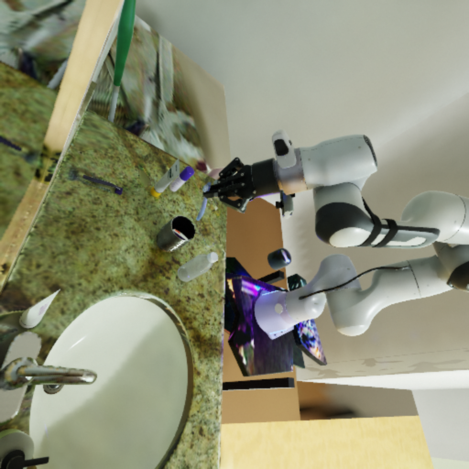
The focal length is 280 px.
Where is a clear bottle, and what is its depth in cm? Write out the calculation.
Location: (193, 265)
Edge pixels: (190, 260), (199, 275)
Span in the image = sqrt((199 - 190)**2 + (275 - 260)**2) = 17 px
Physical span ~ 5.1 cm
Distance = focal length * physical span / span in the image = 280 * 5.1 / 17 = 84.0 cm
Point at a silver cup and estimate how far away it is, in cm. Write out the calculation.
Location: (179, 223)
Edge pixels: (161, 249), (190, 219)
Span in the image = sqrt((190 - 161)**2 + (249 - 219)**2) = 42 px
Physical span ~ 12.1 cm
Distance = focal length * physical span / span in the image = 280 * 12.1 / 42 = 80.7 cm
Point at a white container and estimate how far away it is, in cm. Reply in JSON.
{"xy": [32, 317], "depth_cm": 48.8}
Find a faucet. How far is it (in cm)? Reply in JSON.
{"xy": [19, 371], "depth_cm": 42.7}
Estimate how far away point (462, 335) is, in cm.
146.2
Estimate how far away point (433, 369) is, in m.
1.505
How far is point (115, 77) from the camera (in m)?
0.777
